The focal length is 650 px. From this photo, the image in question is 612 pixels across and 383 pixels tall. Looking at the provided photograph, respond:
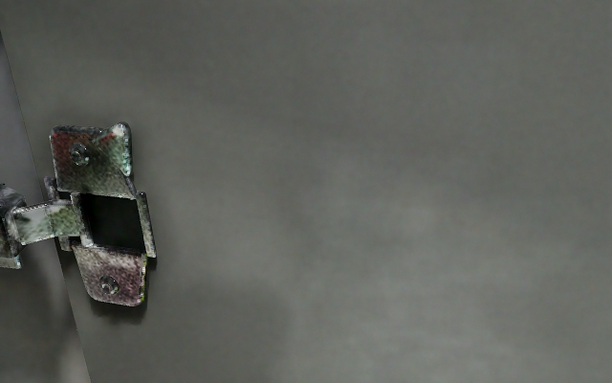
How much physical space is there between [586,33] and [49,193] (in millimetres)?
156

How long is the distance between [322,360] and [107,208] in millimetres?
80

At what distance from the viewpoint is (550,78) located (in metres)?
0.14

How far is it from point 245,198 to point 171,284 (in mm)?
44

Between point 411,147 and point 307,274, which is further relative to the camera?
point 307,274

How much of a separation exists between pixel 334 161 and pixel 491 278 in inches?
1.98

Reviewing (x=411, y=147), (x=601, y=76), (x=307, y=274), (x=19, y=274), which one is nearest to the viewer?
(x=601, y=76)

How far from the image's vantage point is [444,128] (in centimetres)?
15.3

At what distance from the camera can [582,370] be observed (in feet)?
0.55

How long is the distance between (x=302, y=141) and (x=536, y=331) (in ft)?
0.26

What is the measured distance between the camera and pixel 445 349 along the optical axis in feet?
0.59

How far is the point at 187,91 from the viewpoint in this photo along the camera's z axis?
0.17m

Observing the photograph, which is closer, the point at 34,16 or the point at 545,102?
the point at 545,102

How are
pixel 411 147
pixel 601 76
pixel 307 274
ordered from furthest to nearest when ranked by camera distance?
pixel 307 274 → pixel 411 147 → pixel 601 76

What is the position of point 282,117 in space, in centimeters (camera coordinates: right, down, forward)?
(-0.6, -1.9, 16.5)

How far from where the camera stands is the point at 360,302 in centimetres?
18.2

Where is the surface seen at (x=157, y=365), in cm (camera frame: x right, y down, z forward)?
(-5.1, 5.9, 22.1)

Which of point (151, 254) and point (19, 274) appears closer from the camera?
point (151, 254)

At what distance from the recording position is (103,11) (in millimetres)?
169

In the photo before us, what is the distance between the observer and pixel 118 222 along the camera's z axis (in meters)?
0.20

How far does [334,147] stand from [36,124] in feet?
0.30

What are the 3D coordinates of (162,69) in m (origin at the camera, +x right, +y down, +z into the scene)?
(-0.038, -0.032, 0.170)

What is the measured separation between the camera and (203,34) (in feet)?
0.53
